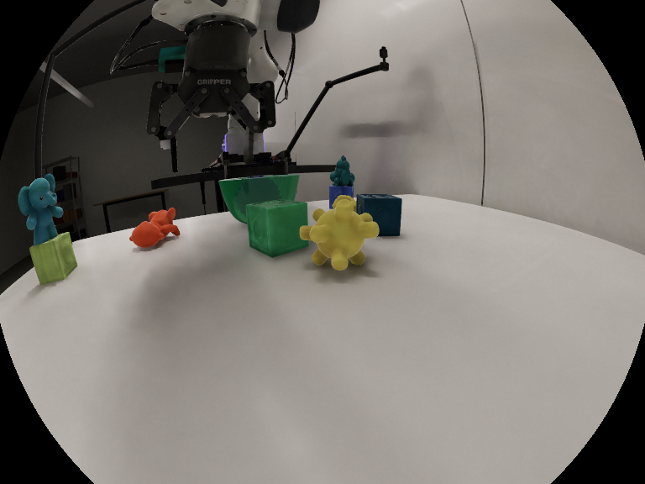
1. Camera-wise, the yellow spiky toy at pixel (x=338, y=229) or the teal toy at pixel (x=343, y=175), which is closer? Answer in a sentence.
Between the yellow spiky toy at pixel (x=338, y=229) and the teal toy at pixel (x=343, y=175), the one closer to the camera is the yellow spiky toy.
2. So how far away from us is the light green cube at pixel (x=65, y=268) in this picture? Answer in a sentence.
In camera coordinates, the light green cube at pixel (x=65, y=268) has a depth of 16.4 cm.
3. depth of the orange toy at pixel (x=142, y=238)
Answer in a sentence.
The distance between the lens and the orange toy at pixel (x=142, y=238) is 26.4 cm.
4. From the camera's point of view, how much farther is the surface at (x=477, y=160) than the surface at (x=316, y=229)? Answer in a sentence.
Depth-wise, the surface at (x=477, y=160) exceeds the surface at (x=316, y=229) by 44.6 cm.
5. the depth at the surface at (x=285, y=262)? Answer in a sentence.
In camera coordinates, the surface at (x=285, y=262) has a depth of 23.3 cm.
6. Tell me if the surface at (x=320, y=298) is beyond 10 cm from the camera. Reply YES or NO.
YES
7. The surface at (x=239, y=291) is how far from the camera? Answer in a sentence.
Measured from the camera, the surface at (x=239, y=291) is 17.6 cm away.
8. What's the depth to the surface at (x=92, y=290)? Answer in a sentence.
The estimated depth of the surface at (x=92, y=290) from the camera is 15.1 cm.
